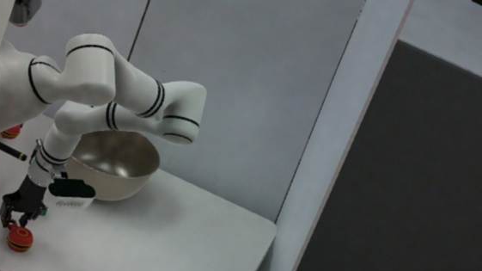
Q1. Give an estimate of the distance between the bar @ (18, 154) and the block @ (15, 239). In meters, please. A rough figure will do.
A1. 0.2 meters

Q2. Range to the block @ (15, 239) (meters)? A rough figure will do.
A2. 4.1 meters

